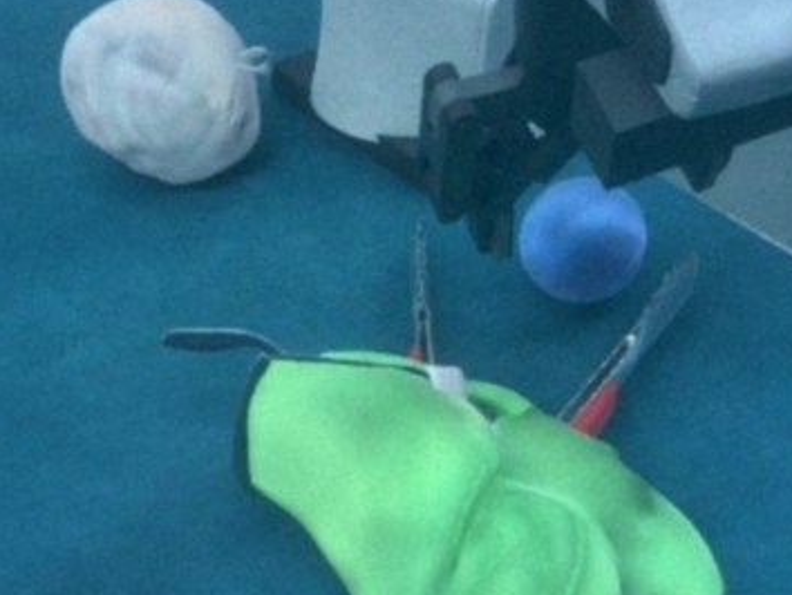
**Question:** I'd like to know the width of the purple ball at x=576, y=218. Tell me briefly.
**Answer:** Close to 59 millimeters.

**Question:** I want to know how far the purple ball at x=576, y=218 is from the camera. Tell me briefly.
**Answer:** Roughly 487 millimeters from the viewpoint.

